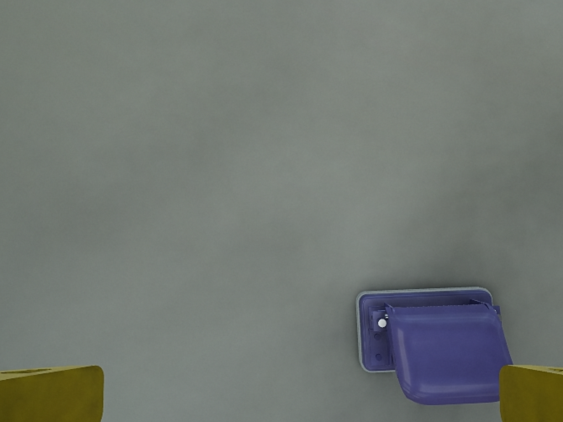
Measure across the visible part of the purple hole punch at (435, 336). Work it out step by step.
Actual size ≈ 7.2 cm
Edges: (434, 291), (438, 405)
Apparent size = sqrt((438 - 434)^2 + (405 - 291)^2) = 114 px
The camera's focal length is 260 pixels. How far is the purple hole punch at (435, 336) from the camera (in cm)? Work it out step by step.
Distance from the camera = focal length * actual size / apparent size = 260 * 7.2 / 114 = 16.4 cm
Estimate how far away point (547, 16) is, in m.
0.245
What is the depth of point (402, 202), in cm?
22.0
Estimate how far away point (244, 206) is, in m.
0.217
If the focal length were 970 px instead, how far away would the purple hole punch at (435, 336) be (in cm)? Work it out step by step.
Distance from the camera = focal length * actual size / apparent size = 970 * 7.2 / 114 = 61.3 cm
